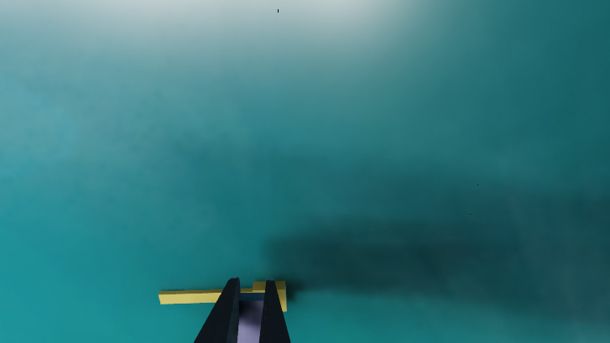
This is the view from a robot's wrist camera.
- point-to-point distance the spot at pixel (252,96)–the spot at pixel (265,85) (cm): 0.3
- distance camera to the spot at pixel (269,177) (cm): 9.8
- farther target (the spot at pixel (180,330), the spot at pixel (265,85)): spot at pixel (180,330)
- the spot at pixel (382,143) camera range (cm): 9.4
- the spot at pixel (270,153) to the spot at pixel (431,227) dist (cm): 3.7
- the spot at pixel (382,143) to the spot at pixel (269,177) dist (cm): 2.2
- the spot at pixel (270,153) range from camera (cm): 9.5
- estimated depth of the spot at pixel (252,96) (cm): 8.9
